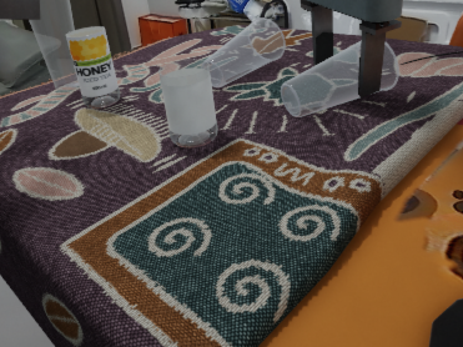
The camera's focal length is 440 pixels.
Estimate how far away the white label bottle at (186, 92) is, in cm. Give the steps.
True span ≈ 10.9 cm
Edges: (182, 60), (195, 147)
Span in pixels = √((195 − 182)² + (147 − 60)²) = 88 px
Depth = focal length × true span ÷ span in pixels = 440 × 10.9 ÷ 88 = 54.5 cm
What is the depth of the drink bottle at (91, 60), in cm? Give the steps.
True span ≈ 12.8 cm
Edges: (84, 27), (103, 107)
Span in pixels = √((103 − 84)² + (107 − 27)²) = 82 px
Depth = focal length × true span ÷ span in pixels = 440 × 12.8 ÷ 82 = 68.7 cm
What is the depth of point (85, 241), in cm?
39.5
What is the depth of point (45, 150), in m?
0.571
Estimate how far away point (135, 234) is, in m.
0.396
